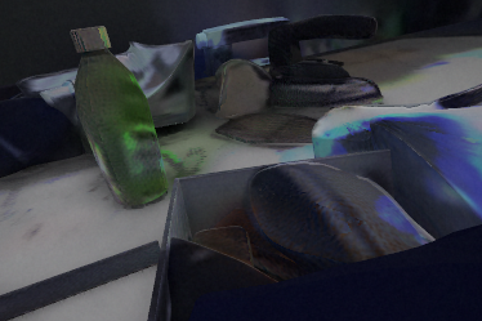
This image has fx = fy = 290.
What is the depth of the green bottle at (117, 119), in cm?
27.7
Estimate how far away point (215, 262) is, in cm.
14.6
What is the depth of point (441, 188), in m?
0.16
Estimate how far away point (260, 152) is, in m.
0.42
